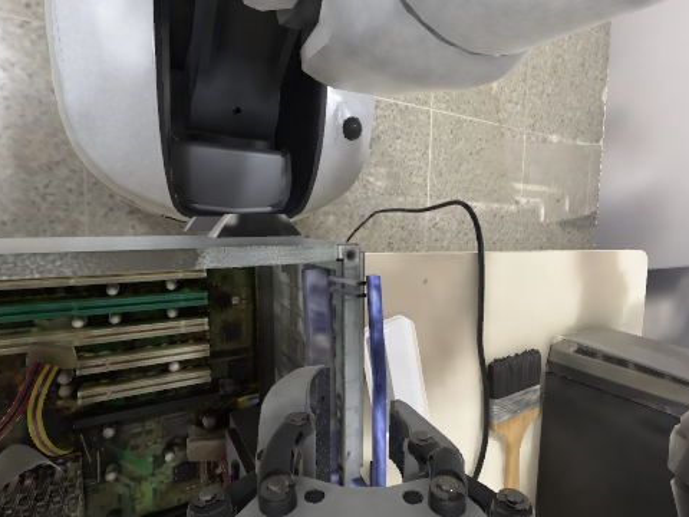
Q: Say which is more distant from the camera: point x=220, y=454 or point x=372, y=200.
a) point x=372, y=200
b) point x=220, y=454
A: a
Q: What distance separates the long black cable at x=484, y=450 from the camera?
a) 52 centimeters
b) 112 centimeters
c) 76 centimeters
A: a
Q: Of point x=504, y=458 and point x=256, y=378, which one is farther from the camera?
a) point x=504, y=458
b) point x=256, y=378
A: a
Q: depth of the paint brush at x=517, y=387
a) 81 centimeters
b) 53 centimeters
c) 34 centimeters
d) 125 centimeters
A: b
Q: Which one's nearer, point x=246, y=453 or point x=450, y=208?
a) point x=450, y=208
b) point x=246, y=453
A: b
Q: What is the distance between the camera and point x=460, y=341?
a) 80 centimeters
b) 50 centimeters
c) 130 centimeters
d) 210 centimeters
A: b
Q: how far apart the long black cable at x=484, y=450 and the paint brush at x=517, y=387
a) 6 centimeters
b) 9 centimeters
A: b
